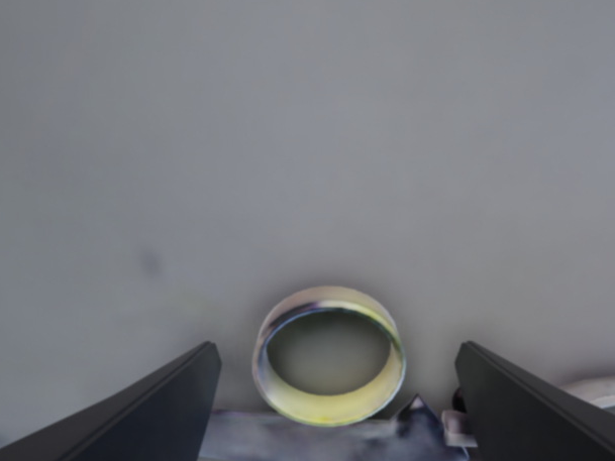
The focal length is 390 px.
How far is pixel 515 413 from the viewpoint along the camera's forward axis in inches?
2.95

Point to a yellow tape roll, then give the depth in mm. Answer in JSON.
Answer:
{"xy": [328, 416], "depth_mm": 116}

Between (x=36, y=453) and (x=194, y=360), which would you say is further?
(x=194, y=360)

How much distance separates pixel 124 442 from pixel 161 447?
0.59 inches

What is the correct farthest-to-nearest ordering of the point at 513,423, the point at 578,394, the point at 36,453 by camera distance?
the point at 578,394, the point at 513,423, the point at 36,453

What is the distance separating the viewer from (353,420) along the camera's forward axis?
11.5 cm

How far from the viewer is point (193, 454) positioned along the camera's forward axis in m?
0.094

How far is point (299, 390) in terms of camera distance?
0.403ft

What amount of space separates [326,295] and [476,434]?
51 millimetres

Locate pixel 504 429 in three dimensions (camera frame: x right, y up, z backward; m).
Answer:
(0.041, -0.042, -0.080)

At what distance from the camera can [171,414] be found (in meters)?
0.081

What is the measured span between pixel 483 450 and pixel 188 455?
0.226 ft

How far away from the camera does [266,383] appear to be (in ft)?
0.367

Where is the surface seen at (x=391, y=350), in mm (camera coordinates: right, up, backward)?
(25, -36, -115)

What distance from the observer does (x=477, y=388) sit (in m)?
0.093

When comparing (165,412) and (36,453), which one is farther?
(165,412)

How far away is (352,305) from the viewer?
10.1 centimetres
